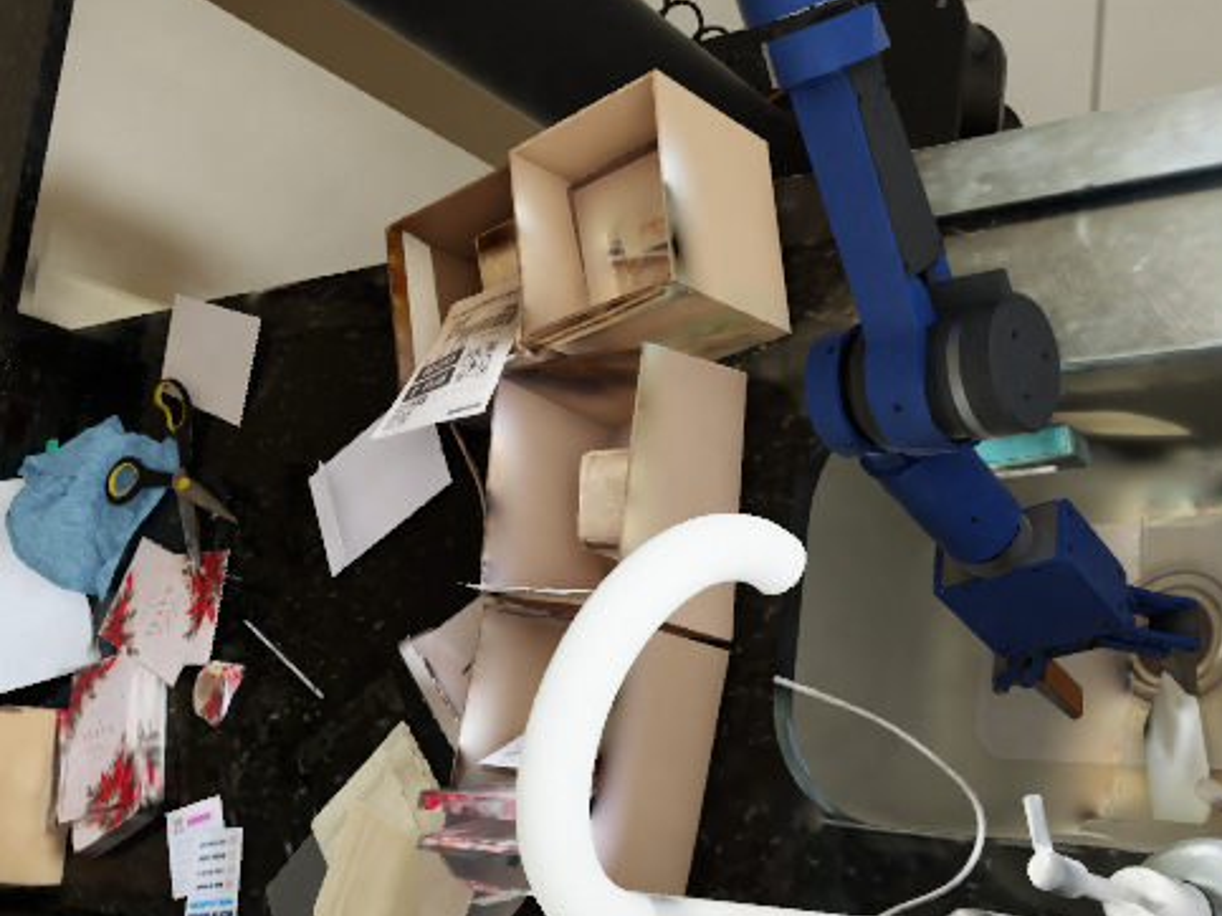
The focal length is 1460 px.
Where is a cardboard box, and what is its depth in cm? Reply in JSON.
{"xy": [697, 309], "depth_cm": 95.2}
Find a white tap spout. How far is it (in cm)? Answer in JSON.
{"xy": [623, 616], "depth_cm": 51.8}
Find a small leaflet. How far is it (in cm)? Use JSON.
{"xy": [218, 907], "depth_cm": 123.4}
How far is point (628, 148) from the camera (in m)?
1.017
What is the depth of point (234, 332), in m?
1.357
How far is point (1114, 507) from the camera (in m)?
1.040
